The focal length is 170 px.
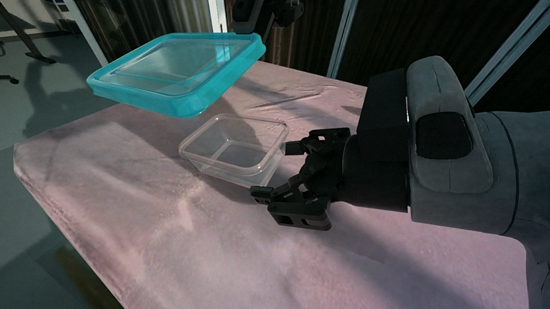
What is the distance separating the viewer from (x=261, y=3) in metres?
0.15

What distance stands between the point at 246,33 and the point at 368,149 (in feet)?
0.46

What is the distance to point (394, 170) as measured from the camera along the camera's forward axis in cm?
13.3

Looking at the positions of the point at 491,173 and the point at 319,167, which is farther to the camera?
the point at 319,167

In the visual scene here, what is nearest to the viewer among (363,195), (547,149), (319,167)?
(547,149)

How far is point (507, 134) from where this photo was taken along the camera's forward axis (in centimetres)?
10.3

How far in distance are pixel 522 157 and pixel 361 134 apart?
0.08 meters

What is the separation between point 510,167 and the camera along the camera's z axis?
0.315 feet

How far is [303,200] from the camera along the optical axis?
0.20 metres

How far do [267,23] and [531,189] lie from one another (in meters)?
0.22

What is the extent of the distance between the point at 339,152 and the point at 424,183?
9.1cm

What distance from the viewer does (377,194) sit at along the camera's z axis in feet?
0.47

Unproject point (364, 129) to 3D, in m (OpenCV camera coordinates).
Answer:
(0.053, -0.015, 0.103)

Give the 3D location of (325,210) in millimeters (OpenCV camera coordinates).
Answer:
(43, 48, 148)

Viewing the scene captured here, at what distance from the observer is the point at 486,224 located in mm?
109

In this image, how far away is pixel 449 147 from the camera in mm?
100

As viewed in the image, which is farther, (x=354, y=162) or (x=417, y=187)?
(x=354, y=162)
